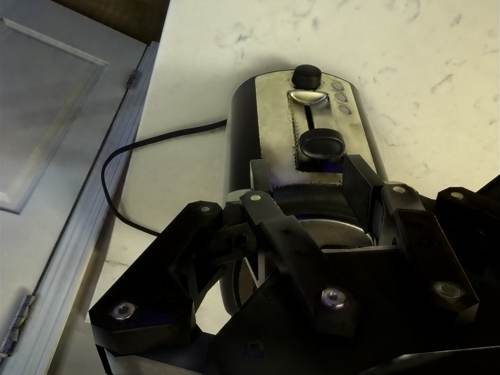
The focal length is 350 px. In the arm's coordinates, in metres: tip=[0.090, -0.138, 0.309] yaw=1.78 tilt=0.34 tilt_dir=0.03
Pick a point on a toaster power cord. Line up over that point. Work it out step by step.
Toaster power cord: at (200, 130)
Where the gripper would land: (279, 9)
Error right in the picture: about -0.091 m
Error up in the picture: about -0.133 m
Picture right, in the arm's axes = (cos(yaw), sin(yaw)) = (cos(1.78), sin(1.78)) = (-0.208, 0.978)
Picture up, in the arm's axes = (-sin(yaw), cos(yaw)) = (-0.978, -0.208)
Move = error right * picture right + error up * picture up = -0.091 * (-0.208, 0.978) + (-0.133) * (-0.978, -0.208) = (0.149, -0.061) m
New position = tip + move = (0.090, -0.138) + (0.149, -0.061) = (0.239, -0.199) m
Length of the move = sqrt(0.149^2 + (-0.061)^2) = 0.161 m
Lined up before moving (within 0.02 m)? 0.161 >= 0.02, so no
